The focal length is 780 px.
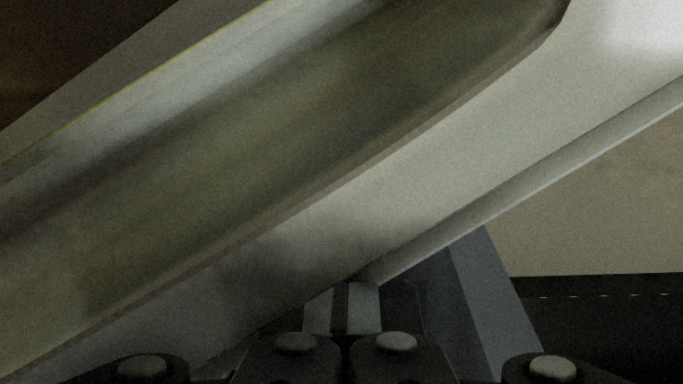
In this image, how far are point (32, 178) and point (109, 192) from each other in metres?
0.013

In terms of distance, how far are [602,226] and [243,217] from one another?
97.8 centimetres

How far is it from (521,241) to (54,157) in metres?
0.947

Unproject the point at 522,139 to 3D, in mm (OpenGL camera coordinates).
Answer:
(24, 7, -103)

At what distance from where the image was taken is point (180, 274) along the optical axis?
110mm

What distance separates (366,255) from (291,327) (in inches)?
0.68

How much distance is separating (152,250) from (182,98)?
27 mm

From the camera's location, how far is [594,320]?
1.008 meters

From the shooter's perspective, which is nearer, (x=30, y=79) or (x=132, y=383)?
(x=132, y=383)

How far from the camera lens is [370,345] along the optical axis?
0.328 ft

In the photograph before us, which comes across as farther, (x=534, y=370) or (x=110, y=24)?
(x=110, y=24)

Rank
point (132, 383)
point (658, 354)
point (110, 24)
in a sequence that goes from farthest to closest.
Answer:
point (658, 354)
point (110, 24)
point (132, 383)

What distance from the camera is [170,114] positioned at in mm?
134

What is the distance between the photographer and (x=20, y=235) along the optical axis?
0.468 ft

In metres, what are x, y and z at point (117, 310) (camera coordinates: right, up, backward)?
(-0.032, -0.017, -0.112)

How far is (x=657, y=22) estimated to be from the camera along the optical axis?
9.8cm

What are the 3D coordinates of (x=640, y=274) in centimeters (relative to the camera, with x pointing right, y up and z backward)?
(40.3, -11.1, -104.7)

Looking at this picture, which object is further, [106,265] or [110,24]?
[110,24]

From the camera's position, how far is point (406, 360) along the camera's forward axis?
0.096 metres

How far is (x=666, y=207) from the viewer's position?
3.332 feet

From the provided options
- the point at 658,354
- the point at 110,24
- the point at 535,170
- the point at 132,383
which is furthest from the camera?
the point at 658,354

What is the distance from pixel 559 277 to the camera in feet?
3.419
